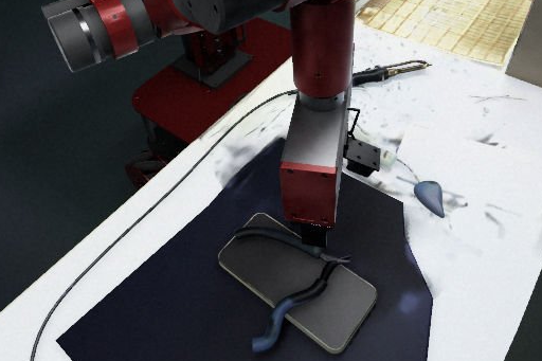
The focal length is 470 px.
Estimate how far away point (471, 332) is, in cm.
45.2
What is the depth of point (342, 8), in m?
0.311
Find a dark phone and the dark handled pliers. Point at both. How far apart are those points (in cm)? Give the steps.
Dark phone: at (268, 271), depth ≈ 50.0 cm
Dark handled pliers: at (297, 298), depth ≈ 46.8 cm
Gap across the image ≈ 3.3 cm
Depth gap = 50.0 − 46.8 = 3.2 cm
Distance = √(gap across the image² + depth gap²) = √(3.3² + 3.2²) = 4.6 cm
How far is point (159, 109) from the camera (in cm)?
130.3
